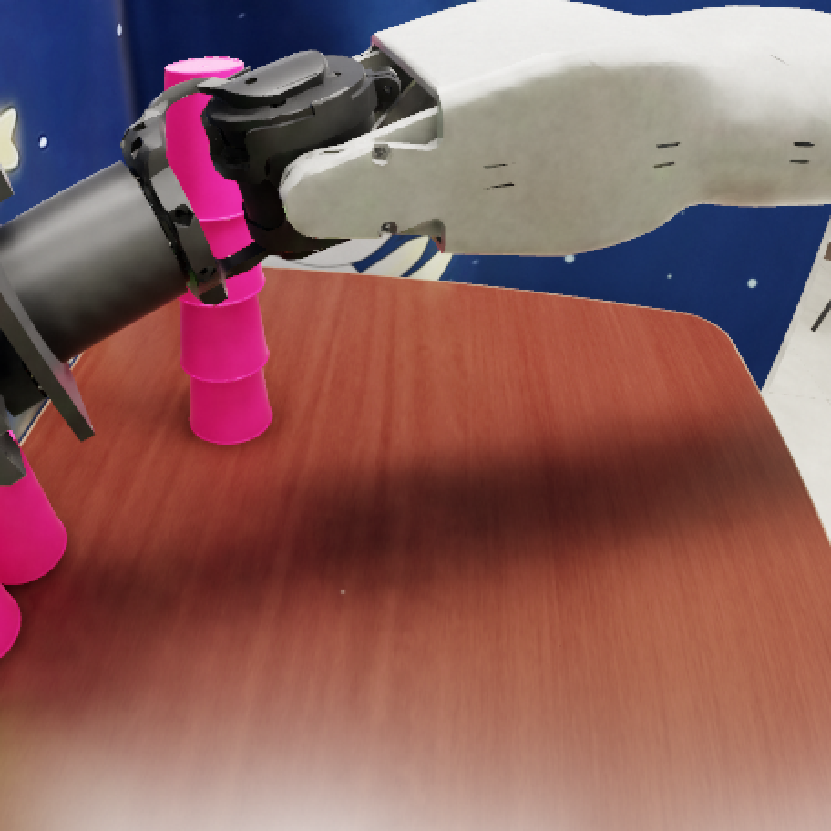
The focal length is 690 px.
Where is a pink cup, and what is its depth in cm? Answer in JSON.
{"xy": [250, 418], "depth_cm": 46.5}
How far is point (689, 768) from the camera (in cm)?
29.2
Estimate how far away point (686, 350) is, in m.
0.577
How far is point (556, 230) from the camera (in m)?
0.251
